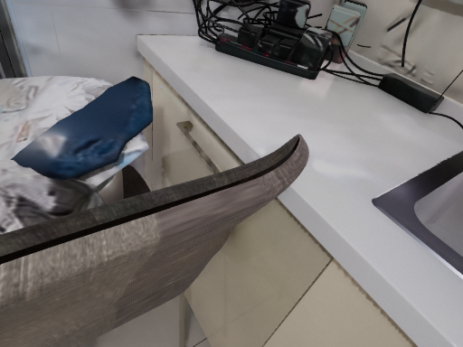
[INFO] deeper object, the black power strip @ [231, 44] vs the chair: the black power strip
[INFO] width of the black charger in scene: 6cm
[INFO] viewer distance to the black plug @ [270, 47]: 67cm
